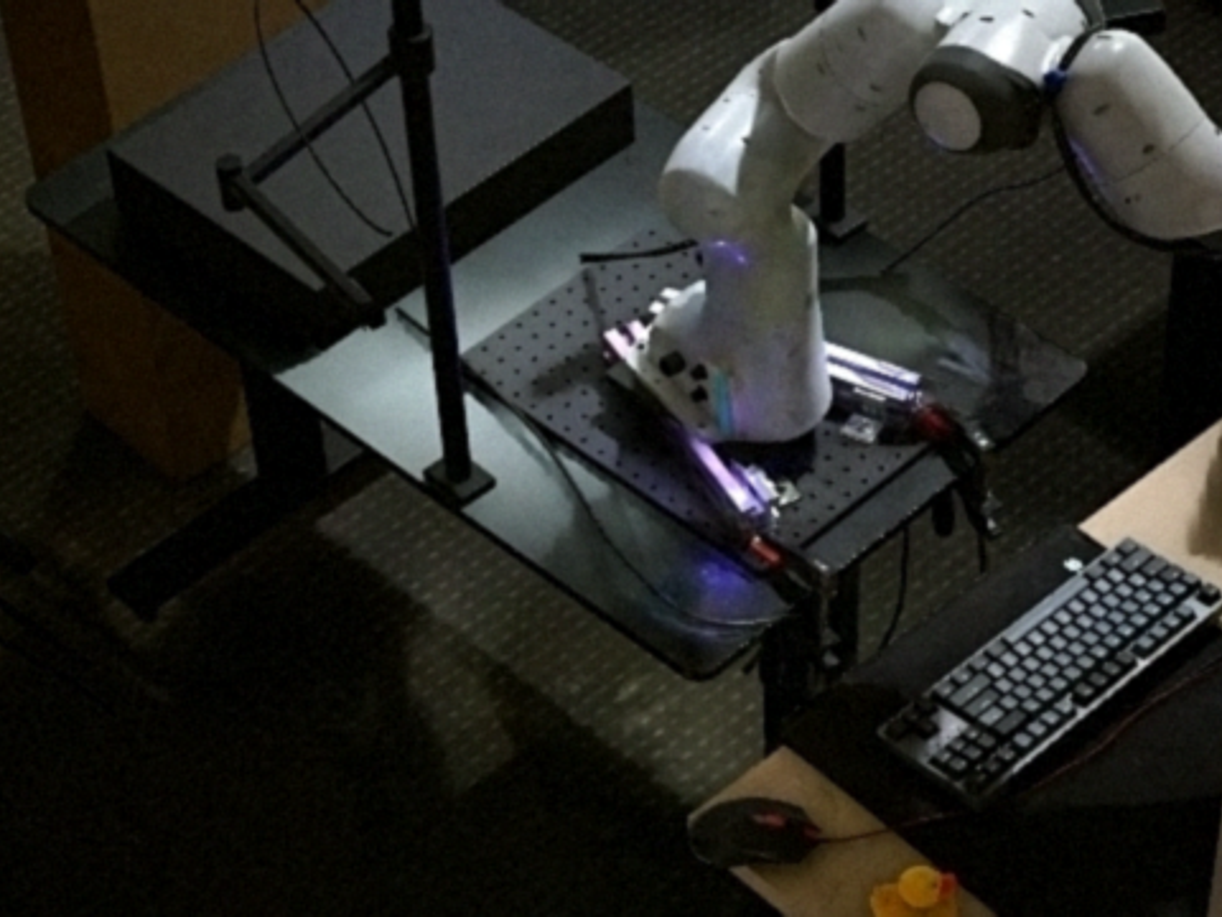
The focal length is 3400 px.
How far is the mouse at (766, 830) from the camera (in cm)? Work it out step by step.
Actual size ≈ 12.0 cm
Endpoints: (687, 834), (819, 829)
Apparent size = √((819 - 687)² + (834 - 829)²) = 132 px
Depth = focal length · actual size / apparent size = 3400 · 12.0 / 132 = 309.1 cm
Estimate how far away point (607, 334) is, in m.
3.568
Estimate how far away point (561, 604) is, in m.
4.382
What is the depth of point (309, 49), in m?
3.892
